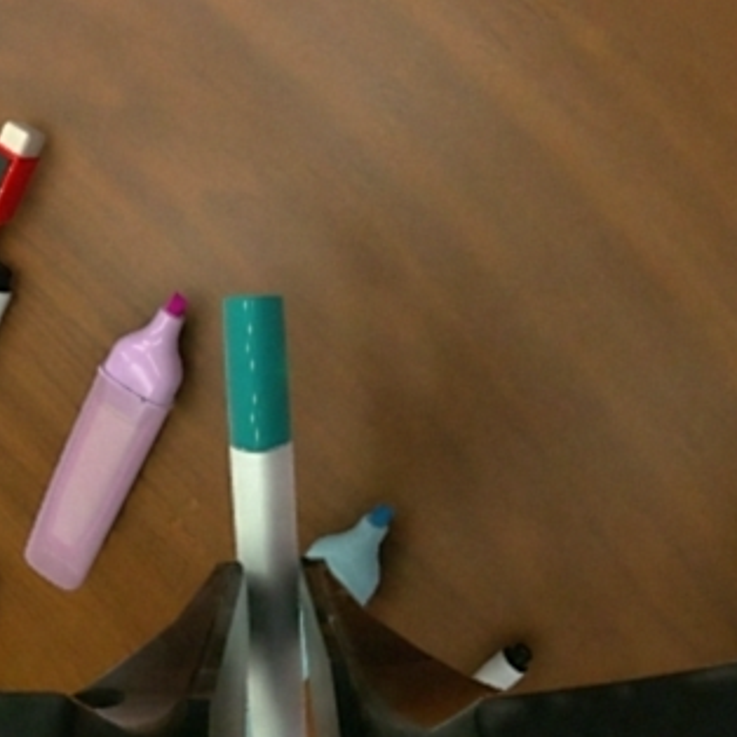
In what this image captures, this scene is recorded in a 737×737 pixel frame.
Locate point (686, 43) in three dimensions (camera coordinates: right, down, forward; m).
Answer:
(0.082, -0.086, 0.148)

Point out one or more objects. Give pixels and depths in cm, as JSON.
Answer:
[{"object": "teal marker cap", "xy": [245, 322], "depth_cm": 12.5}, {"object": "white marker", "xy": [264, 503], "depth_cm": 12.9}, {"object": "light purple highlighter", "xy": [139, 393], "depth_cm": 17.9}]

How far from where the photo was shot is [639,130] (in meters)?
0.15

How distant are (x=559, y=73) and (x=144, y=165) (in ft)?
0.37

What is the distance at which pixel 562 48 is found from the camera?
15.5 centimetres

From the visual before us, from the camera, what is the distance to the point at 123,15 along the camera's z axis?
172mm

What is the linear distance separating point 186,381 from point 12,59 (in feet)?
0.40

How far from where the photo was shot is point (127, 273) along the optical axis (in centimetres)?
18.7

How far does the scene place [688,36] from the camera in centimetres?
14.8

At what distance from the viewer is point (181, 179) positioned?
0.18 metres

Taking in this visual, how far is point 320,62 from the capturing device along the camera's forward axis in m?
0.17

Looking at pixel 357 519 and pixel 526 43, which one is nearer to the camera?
pixel 526 43

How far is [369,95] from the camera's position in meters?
0.17

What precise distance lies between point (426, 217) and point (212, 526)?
11.1 centimetres

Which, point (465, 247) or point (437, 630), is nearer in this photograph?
point (465, 247)

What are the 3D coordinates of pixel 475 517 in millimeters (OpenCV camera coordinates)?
(30, 40, 182)

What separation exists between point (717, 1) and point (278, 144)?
123 millimetres
